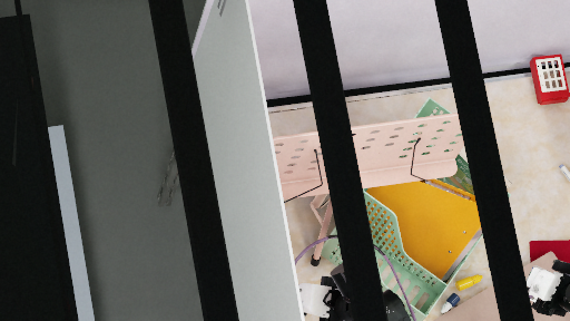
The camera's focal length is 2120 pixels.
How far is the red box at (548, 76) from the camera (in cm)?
458.6
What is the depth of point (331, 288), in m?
4.004
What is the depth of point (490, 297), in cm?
443.7
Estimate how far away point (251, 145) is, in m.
3.696
